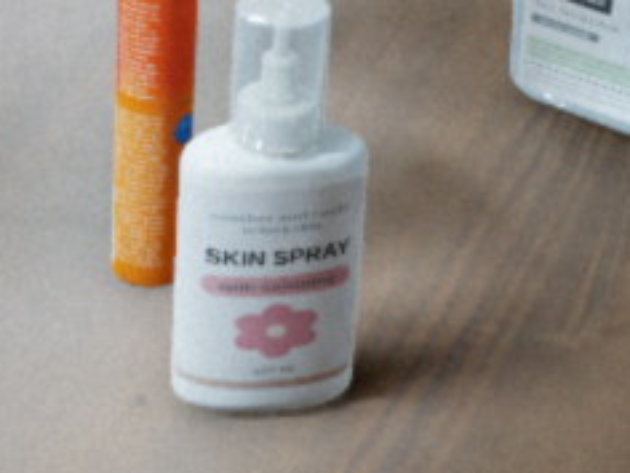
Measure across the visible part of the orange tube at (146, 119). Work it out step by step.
True size ≈ 2.7 cm
Edges: (115, 119), (191, 121)
Size in the image = sqrt((191 - 115)^2 + (121 - 119)^2) = 76 px
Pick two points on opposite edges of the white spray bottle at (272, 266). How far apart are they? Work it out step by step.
True size ≈ 6.1 cm
Edges: (176, 263), (359, 270)
Size in the image = sqrt((359 - 176)^2 + (270 - 263)^2) = 183 px
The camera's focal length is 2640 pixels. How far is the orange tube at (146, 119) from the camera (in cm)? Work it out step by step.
Depth = focal length * true size / size in the image = 2640 * 2.7 / 76 = 93.8 cm
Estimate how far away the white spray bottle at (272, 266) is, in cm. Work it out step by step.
Depth = focal length * true size / size in the image = 2640 * 6.1 / 183 = 88.0 cm
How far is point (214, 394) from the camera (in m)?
0.879
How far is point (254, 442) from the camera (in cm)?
87.2
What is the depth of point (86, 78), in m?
1.092
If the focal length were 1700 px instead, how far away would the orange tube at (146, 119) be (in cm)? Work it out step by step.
Depth = focal length * true size / size in the image = 1700 * 2.7 / 76 = 60.4 cm
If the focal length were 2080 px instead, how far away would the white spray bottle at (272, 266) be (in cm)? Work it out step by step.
Depth = focal length * true size / size in the image = 2080 * 6.1 / 183 = 69.3 cm
